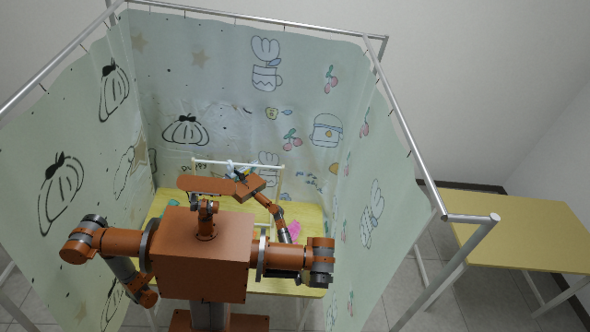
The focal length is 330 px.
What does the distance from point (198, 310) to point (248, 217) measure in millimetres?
432

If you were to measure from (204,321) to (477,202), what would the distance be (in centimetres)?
195.8

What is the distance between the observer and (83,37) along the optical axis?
1.053 meters

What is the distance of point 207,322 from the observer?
1.242m

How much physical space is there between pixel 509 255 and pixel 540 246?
0.275 meters

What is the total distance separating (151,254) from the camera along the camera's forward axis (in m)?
0.890

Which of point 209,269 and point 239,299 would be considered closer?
point 209,269

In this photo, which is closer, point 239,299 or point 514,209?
point 239,299

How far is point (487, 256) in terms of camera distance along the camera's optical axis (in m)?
1.965

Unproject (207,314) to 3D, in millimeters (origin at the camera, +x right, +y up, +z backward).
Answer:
(-313, -532, -1193)

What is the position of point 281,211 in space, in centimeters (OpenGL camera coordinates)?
(-6.1, -20.8, -151.3)

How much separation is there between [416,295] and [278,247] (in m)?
1.945

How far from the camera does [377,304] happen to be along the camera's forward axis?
2432 mm

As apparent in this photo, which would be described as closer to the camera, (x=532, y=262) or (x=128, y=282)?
(x=128, y=282)

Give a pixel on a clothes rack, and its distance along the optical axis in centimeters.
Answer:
(281, 178), 163.9 centimeters

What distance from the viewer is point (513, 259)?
198.0cm

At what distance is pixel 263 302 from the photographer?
232.1 centimetres

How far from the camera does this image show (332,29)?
142.2 centimetres
